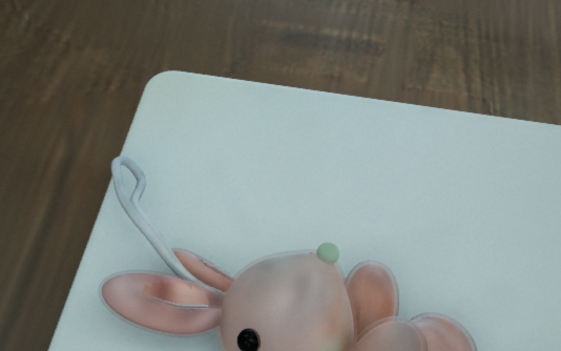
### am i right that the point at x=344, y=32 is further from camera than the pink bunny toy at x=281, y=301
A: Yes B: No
A

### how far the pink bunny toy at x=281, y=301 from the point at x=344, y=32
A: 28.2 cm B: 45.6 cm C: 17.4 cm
A

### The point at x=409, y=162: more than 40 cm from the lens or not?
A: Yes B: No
B

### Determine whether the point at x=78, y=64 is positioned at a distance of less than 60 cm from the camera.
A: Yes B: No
A

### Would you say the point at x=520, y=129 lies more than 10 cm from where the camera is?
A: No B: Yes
B

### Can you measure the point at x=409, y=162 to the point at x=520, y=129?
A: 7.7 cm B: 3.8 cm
B

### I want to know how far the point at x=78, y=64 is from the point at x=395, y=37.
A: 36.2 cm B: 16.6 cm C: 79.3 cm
B

